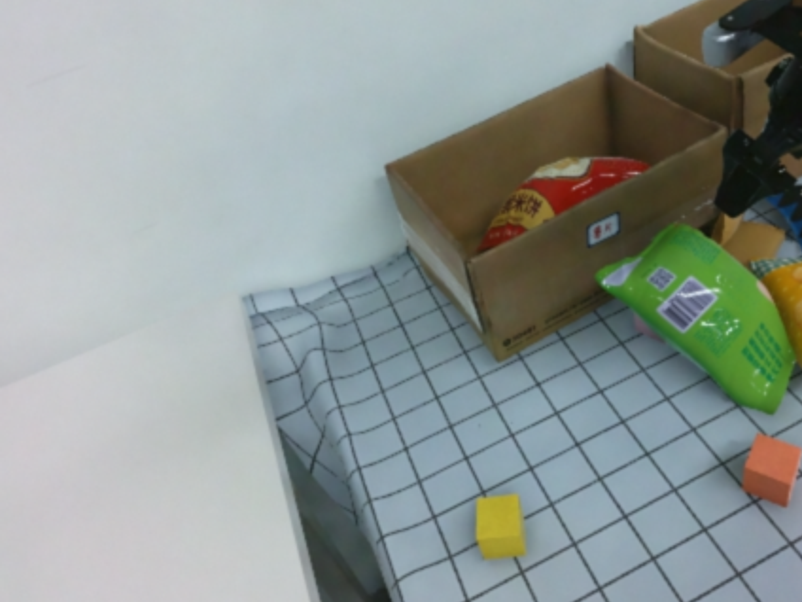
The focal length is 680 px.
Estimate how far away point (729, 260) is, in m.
0.63
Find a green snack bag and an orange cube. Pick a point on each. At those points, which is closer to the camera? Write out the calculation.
Green snack bag: at (700, 279), depth ~ 60.9 cm
Orange cube: at (776, 466), depth ~ 52.8 cm
Compare the depths: 52.8 < 60.9
Closer: orange cube
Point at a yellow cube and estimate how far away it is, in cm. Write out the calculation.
Position in the image: (505, 536)
Edge pixels: (497, 496), (503, 558)
Span in pixels = sqrt((503 - 497)**2 + (558 - 496)**2) = 62 px
Real span ~ 4.9 cm
Depth = focal length * real span / span in pixels = 680 * 4.9 / 62 = 53.7 cm
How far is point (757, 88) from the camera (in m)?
0.70
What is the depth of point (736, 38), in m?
0.48
